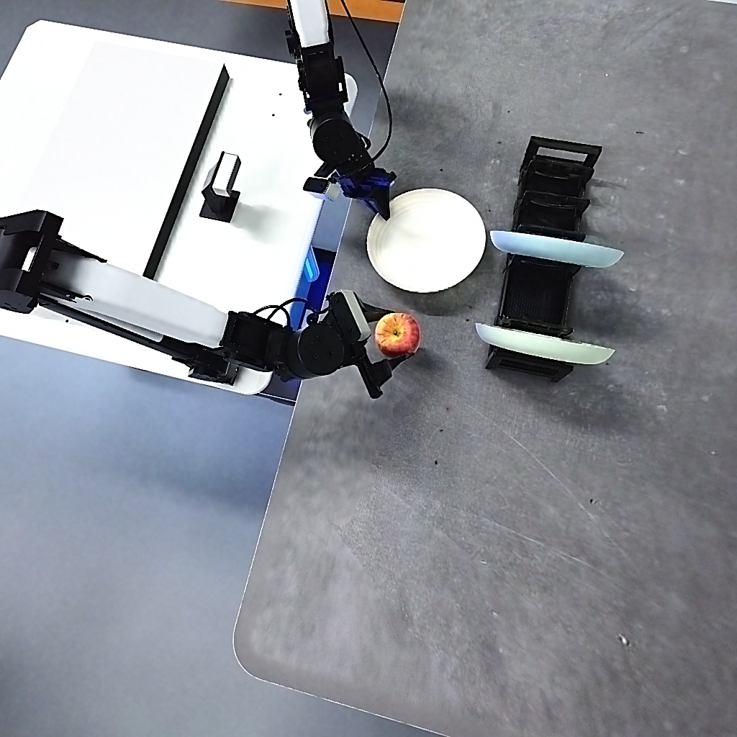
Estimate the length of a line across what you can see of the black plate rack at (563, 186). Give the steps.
Real size: about 11.3 cm
Edges: (518, 183), (583, 193)
Size in pixels = sqrt((583 - 518)^2 + (193 - 183)^2) = 66 px
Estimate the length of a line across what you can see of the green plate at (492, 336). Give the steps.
Real size: about 17.3 cm
Edges: (478, 333), (607, 358)
Size in pixels = sqrt((607 - 478)^2 + (358 - 333)^2) = 131 px
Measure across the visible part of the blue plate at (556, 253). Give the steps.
Real size: about 18.0 cm
Edges: (491, 238), (618, 260)
Size in pixels = sqrt((618 - 491)^2 + (260 - 238)^2) = 129 px
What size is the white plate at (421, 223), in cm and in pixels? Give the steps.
Real size: about 19.9 cm
Edges: (367, 240), (485, 240)
Size in pixels = 485 - 367 = 118 px
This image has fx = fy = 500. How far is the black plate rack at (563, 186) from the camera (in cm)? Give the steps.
Depth = focal length * real size / size in pixels = 500 * 11.3 / 66 = 85.6 cm
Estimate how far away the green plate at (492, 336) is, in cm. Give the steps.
Depth = focal length * real size / size in pixels = 500 * 17.3 / 131 = 66.0 cm
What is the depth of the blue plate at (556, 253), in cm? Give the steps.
Depth = focal length * real size / size in pixels = 500 * 18.0 / 129 = 69.8 cm
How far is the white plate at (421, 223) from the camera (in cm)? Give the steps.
Depth = focal length * real size / size in pixels = 500 * 19.9 / 118 = 84.3 cm
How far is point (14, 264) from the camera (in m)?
0.51
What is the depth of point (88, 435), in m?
1.61
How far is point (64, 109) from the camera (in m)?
0.95
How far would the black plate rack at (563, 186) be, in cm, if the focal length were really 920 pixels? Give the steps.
Depth = focal length * real size / size in pixels = 920 * 11.3 / 66 = 157.5 cm
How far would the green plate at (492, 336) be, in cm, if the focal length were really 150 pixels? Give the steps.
Depth = focal length * real size / size in pixels = 150 * 17.3 / 131 = 19.8 cm
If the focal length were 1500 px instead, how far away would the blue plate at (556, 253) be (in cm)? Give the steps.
Depth = focal length * real size / size in pixels = 1500 * 18.0 / 129 = 209.3 cm
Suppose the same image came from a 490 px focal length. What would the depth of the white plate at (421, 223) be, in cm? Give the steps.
Depth = focal length * real size / size in pixels = 490 * 19.9 / 118 = 82.6 cm
